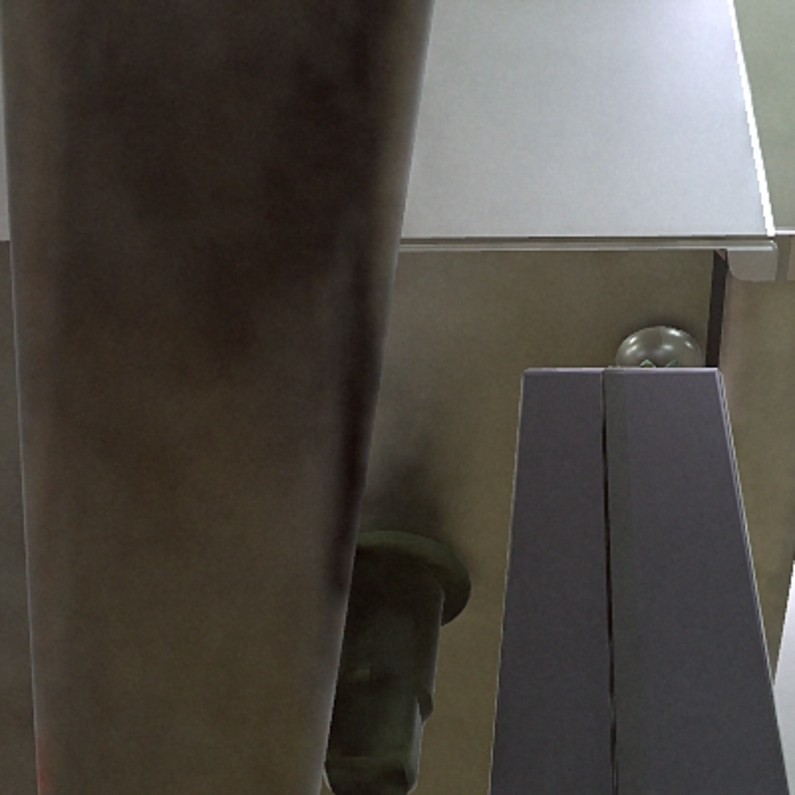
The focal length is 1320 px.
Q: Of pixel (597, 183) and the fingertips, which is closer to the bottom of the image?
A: the fingertips
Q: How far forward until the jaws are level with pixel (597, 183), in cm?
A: approximately 6.1 centimetres
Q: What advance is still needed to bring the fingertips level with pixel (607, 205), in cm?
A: approximately 5.7 centimetres
